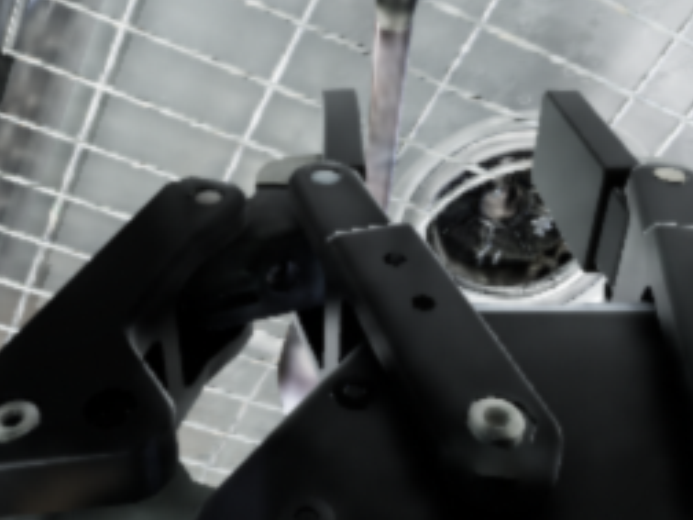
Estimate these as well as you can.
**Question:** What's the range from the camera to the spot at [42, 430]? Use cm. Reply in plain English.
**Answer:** In camera coordinates, the spot at [42, 430] has a depth of 7.7 centimeters.

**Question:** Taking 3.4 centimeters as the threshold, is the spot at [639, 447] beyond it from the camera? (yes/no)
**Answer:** yes

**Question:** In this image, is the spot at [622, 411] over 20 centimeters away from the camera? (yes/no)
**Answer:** no

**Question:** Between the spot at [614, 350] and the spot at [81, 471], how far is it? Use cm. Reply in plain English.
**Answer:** Straight-line distance, the spot at [81, 471] to the spot at [614, 350]: 6.1 centimeters.

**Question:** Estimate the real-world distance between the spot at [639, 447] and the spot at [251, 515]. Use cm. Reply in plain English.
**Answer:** Measured point to point, the spot at [639, 447] and the spot at [251, 515] are 3.9 centimeters apart.

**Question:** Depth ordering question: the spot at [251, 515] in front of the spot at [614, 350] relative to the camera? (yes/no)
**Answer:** yes

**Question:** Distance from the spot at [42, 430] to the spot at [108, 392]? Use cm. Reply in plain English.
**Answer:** The spot at [108, 392] and the spot at [42, 430] sit about 0.8 centimeters from each other.

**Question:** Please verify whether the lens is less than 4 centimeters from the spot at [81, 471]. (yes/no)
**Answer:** no

